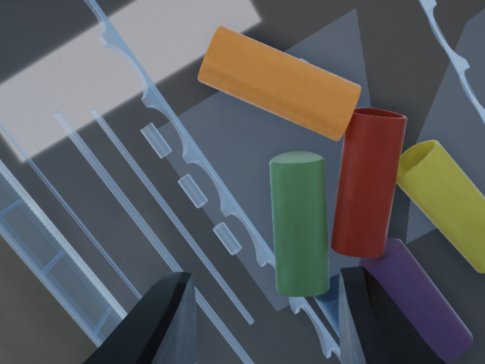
Prompt: In its own camera frame, must the tool tip rise or drop to point straight at the orange cap at (x=241, y=68)?
(A) down
(B) up
Response: B

Prompt: Compute the depth of the red cap at (x=370, y=142) in camera coordinates.
(A) 21.2 centimeters
(B) 5.6 centimeters
(C) 10.9 centimeters
(D) 41.0 centimeters
Response: C

Prompt: To get my fingers lined up with the point at (x=398, y=296), which way and how far do I move sideways?
(A) left: 2.9 centimeters
(B) right: 2.9 centimeters
Response: B

Prompt: Compute the lateral displacement of the green cap at (x=311, y=254) from the center of the fingertips. Answer in cm.
Response: Right: 0.8 centimeters.

Prompt: Which way should you move, and how far in each direction, so you point directly at the yellow cap at (x=475, y=222)?
(A) right: 4.5 centimeters; up: 1.3 centimeters
(B) left: 4.5 centimeters; up: 1.3 centimeters
Response: A

Prompt: Estimate the vertical offset, in the gripper's frame, from the end-effector axis to the green cap at (x=311, y=254). Answer in cm.
Response: Up: 0.6 centimeters.

Prompt: Determine whether the point at (x=327, y=129) is within 3 centimeters of the end-effector fingertips.
(A) No
(B) Yes
Response: A

